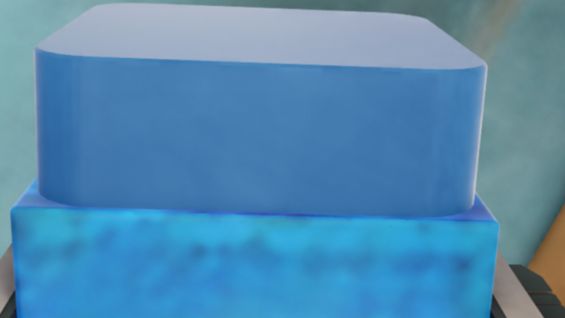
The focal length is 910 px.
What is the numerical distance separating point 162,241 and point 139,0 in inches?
6.55

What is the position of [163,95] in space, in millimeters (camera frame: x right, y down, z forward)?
(-15, -8, 115)

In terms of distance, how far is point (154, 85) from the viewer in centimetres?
11.5

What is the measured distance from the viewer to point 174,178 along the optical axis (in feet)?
0.387

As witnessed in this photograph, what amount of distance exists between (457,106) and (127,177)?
0.044 metres

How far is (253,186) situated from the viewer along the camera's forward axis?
0.389 feet

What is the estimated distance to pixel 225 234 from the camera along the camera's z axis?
119mm

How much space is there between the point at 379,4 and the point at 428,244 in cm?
16.7

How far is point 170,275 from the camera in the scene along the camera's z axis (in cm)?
12.1

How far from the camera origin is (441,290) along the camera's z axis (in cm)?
12.2

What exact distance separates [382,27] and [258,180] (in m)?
0.045

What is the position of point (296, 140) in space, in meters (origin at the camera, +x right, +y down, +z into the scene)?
(0.002, -0.002, 0.117)

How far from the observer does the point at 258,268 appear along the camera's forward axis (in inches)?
4.75

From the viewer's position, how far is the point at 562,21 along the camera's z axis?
11.02 inches

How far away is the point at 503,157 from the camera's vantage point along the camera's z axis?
292mm

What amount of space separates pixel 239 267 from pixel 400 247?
22 mm

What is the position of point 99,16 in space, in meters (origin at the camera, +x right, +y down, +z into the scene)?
(-0.030, -0.023, 0.150)

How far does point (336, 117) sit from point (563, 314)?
0.152ft
